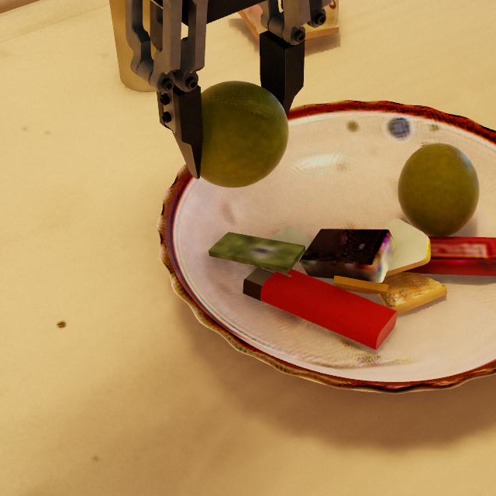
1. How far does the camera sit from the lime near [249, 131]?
The lime near [249, 131] sits about 0.403 m away.
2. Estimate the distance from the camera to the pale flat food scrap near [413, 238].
0.454 m or so.
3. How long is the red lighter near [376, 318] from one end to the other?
It measures roughly 0.080 m.
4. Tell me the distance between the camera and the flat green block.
Roughly 0.475 m.
